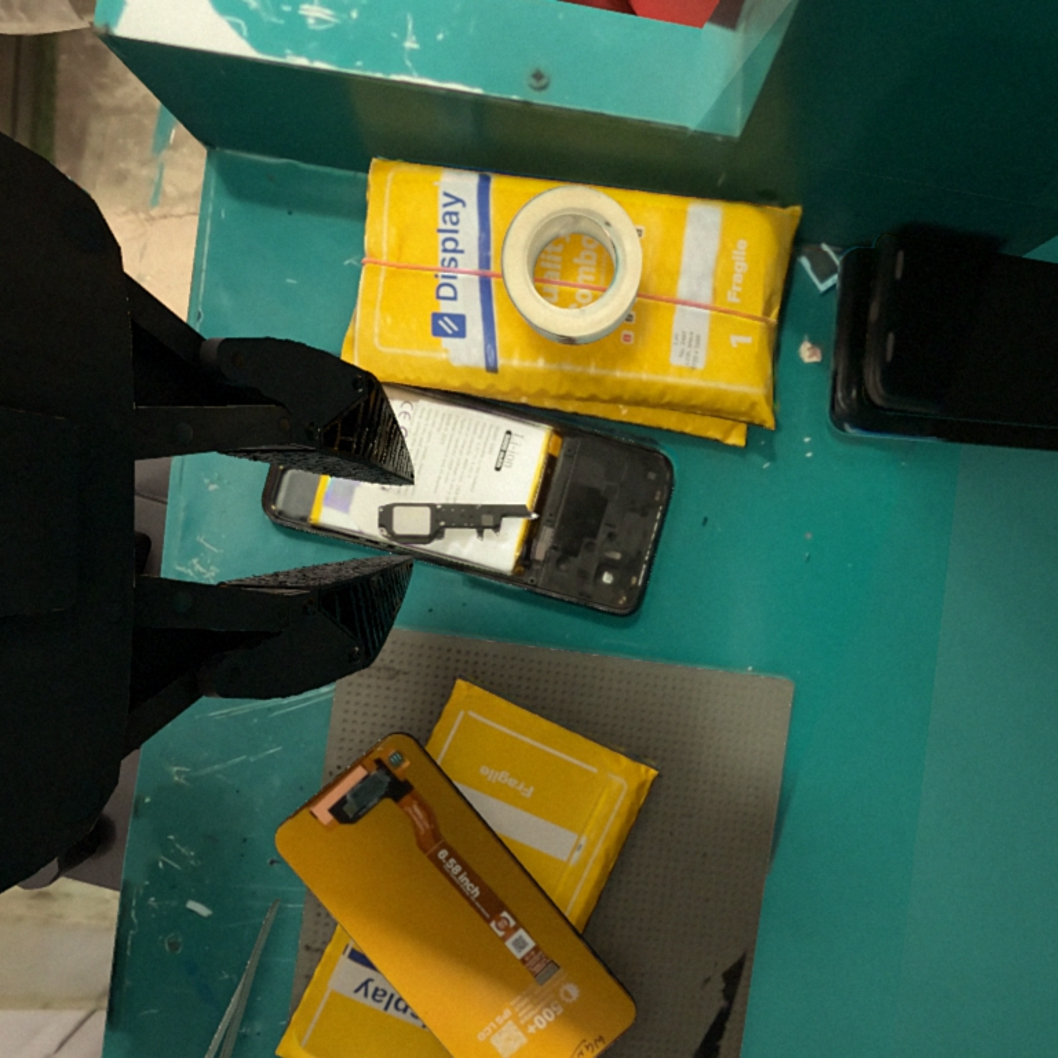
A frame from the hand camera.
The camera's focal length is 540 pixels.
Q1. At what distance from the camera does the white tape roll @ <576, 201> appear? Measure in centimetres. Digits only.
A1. 18.3

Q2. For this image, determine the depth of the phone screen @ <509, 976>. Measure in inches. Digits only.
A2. 8.7

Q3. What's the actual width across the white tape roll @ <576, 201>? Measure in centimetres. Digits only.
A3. 4.9

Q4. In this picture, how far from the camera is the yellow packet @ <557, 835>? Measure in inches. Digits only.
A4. 8.9

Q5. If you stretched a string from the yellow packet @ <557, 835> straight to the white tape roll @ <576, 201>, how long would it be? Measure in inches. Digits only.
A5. 9.6

